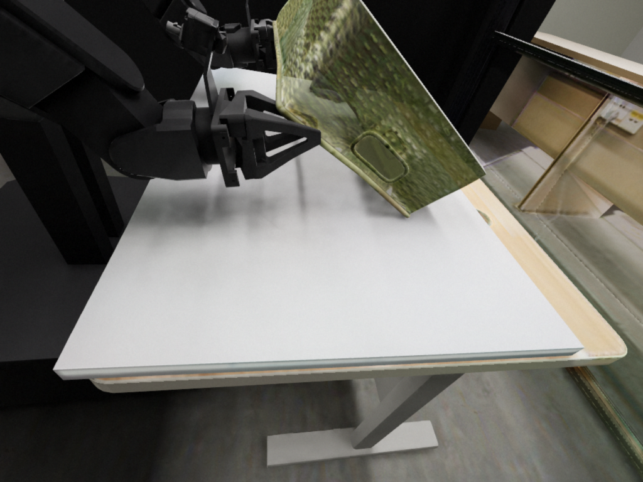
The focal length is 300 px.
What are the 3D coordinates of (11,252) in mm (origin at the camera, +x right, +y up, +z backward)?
(-722, -27, -694)

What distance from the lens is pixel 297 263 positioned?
0.34 m

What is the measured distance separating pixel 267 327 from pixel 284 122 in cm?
19.6

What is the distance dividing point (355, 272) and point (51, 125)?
57.5 cm

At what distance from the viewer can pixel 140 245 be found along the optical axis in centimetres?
31.8

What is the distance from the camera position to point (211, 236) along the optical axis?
0.35m

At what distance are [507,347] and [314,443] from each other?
0.59 meters

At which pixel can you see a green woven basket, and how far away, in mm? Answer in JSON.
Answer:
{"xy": [414, 170], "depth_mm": 380}

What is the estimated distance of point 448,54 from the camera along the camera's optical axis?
5.575ft

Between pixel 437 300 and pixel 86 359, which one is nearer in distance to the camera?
pixel 86 359

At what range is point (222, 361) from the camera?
24.7 centimetres

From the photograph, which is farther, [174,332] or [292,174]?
[292,174]

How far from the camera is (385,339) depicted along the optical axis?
0.29m

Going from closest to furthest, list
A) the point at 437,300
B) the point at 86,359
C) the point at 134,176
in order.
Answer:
the point at 86,359 < the point at 134,176 < the point at 437,300

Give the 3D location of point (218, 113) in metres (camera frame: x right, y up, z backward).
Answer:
(-0.095, 0.119, -0.276)

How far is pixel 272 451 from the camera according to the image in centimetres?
68.6

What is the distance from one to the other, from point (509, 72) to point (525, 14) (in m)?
0.23

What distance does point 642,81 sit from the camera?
4.018 feet
